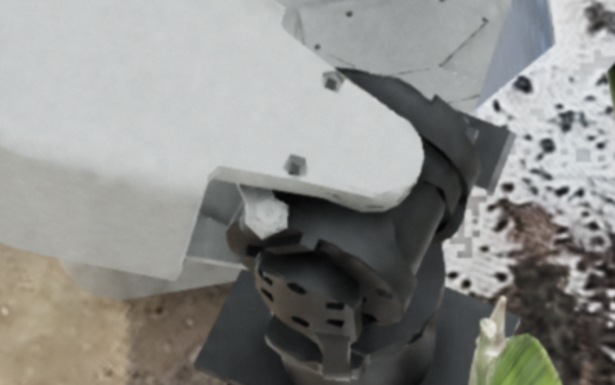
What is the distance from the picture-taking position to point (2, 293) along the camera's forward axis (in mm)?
1596

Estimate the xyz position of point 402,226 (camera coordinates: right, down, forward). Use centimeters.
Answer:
(2.9, 1.0, 67.7)

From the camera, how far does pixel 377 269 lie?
0.667 m

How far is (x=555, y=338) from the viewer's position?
934 millimetres

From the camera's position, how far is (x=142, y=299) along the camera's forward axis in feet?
5.215

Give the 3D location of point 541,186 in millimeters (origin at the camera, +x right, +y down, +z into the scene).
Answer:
(103, -3, 970)

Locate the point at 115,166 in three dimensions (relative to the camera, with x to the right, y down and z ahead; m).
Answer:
(-0.056, -0.008, 0.647)

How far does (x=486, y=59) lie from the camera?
1391 mm

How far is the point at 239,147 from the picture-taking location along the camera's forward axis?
2.140ft

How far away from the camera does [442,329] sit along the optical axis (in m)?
0.810

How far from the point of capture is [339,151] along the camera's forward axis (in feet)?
2.155

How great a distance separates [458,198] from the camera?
70.1 cm
